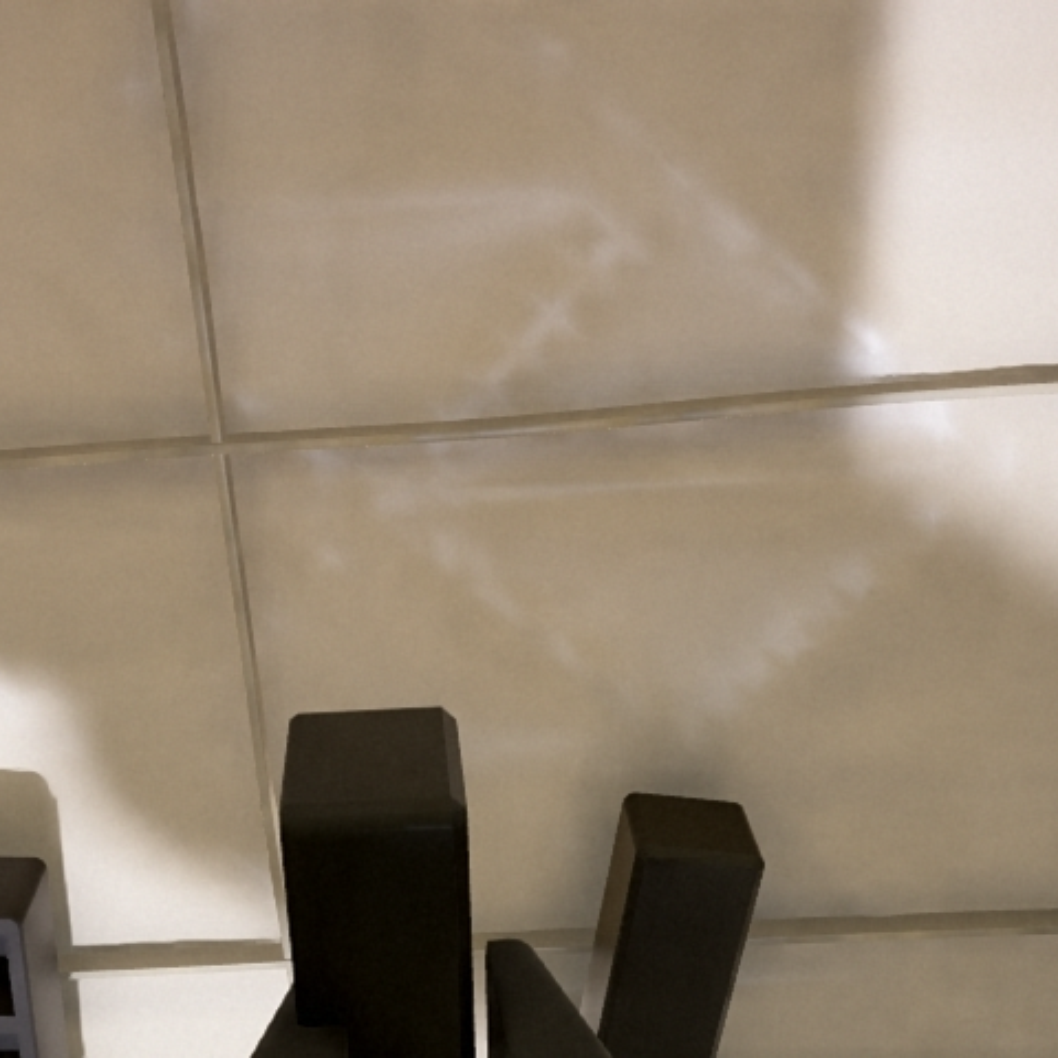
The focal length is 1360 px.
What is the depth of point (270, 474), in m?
0.15
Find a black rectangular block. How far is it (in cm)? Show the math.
Pixel: (366, 970)
Edges: (284, 887), (469, 881)
Size in the image = √((469 − 284)² + (887 − 881)²) = 185 px
Physical size ≈ 1.2 cm
Distance = focal length × physical size / size in the image = 1360 × 1.2 / 185 = 8.8 cm
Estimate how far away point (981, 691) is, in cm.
15.4
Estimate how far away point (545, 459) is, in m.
0.14
